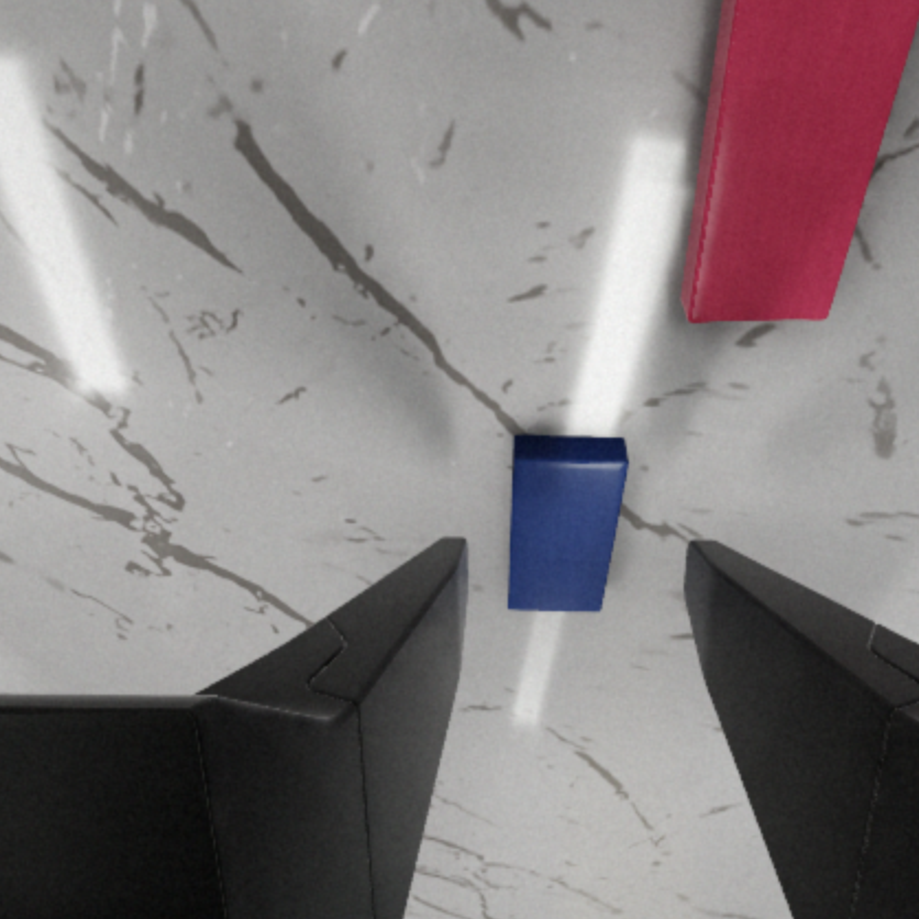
The blue domino at column 577, row 478: how wide? Answer: 20 mm
depth check: the crimson domino at column 843, row 20 vs the blue domino at column 577, row 478, which is farther Answer: the blue domino
